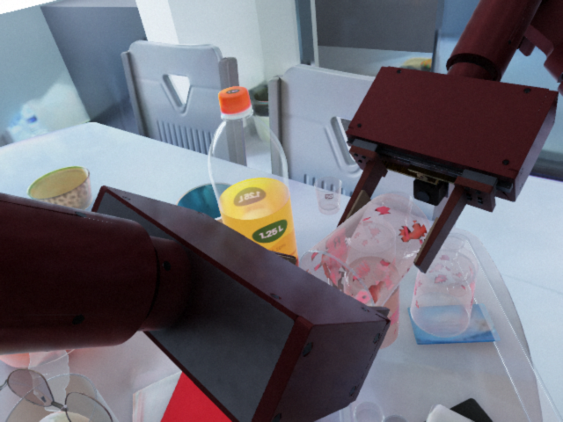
Input: What is the Euclidean distance between the small clear glass seen at (327, 196) and the red patterned glass seen at (448, 273)? Use inches.
Output: 10.3
Input: Give me the depth of the red patterned glass seen at (448, 273). Use inches.
Output: 16.4
Input: Please tell me the depth of the small clear glass seen at (327, 196) as seen from the camera. Use inches.
Output: 25.2
Input: Report the point-to-point distance between the small blue packet seen at (485, 335) and point (205, 56). Use inches.
Output: 31.1
Input: Calculate the distance from point (477, 26) to the dark framed eyeglasses seen at (26, 381). Use inches.
Output: 19.5
Input: Find the depth of the small blue packet seen at (485, 335). Use inches.
Output: 17.9
Input: Given point (85, 313) and the dark framed eyeglasses seen at (26, 381), return the one closer to the camera.
Output: point (85, 313)
Input: Could you estimate how far point (405, 140) is from the camera? Use inches.
Output: 12.8
